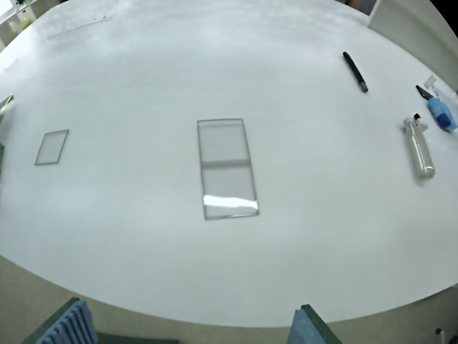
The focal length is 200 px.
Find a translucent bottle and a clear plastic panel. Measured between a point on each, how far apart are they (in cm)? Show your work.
Translucent bottle: pixel (419, 163), depth ≈ 18.2 cm
Clear plastic panel: pixel (220, 168), depth ≈ 19.5 cm
Difference across the image ≈ 30.7 cm
Depth difference = 19.5 − 18.2 = 1.3 cm
Total distance = √(difference across the image² + depth difference²) = √(30.7² + 1.3²) = 30.7 cm
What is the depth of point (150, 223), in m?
0.182
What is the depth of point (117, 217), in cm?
18.4
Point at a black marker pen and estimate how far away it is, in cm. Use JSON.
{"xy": [356, 71], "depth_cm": 25.9}
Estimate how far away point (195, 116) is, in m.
0.223
